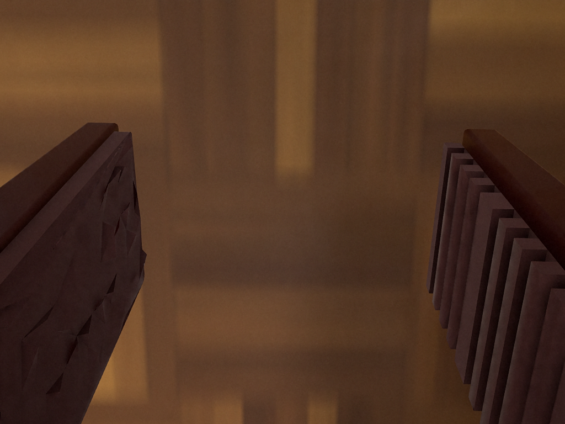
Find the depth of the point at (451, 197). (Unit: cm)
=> 7.1
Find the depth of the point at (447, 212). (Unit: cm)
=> 7.2
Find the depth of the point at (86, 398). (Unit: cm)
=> 5.9
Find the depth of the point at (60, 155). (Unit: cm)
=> 6.4
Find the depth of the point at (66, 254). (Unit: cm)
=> 5.3
